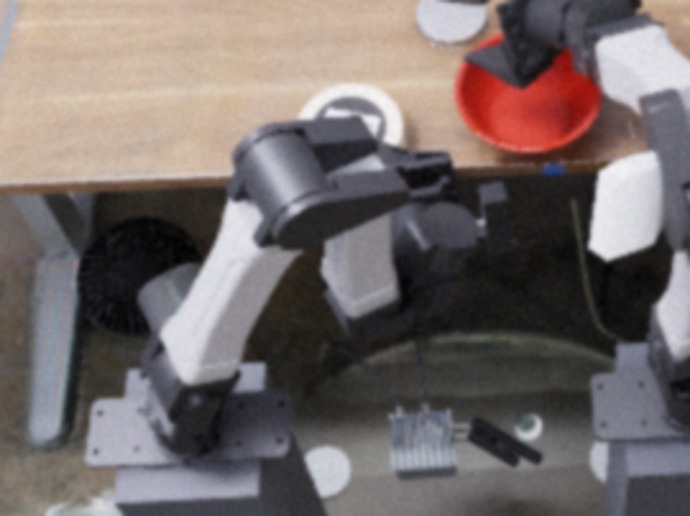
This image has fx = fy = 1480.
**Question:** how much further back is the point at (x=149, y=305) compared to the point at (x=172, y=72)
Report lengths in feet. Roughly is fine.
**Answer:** ~2 feet

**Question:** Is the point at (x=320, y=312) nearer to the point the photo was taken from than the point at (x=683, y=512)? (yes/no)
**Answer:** no

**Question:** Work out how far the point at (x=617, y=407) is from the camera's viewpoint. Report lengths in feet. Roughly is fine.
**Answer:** ~5 feet

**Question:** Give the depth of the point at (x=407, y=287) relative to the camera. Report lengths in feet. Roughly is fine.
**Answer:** ~5 feet

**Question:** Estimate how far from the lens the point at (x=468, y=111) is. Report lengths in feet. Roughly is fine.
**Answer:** ~5 feet

